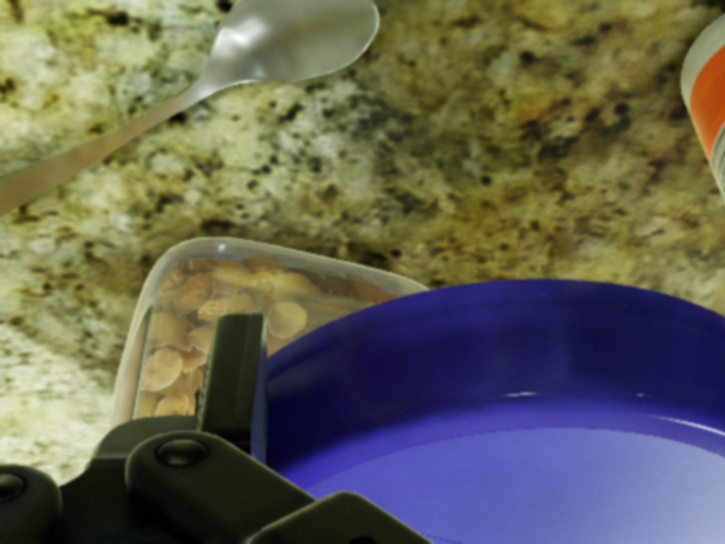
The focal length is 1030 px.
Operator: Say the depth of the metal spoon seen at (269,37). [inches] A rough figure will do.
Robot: 12 inches
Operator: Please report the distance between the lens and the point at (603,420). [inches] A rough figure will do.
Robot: 6 inches
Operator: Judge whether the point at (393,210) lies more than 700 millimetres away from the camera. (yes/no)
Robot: no
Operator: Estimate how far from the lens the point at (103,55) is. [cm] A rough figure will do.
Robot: 32 centimetres
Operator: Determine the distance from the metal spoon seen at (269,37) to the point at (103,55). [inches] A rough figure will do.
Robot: 2 inches
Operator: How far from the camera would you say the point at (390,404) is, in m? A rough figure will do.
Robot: 0.15 metres
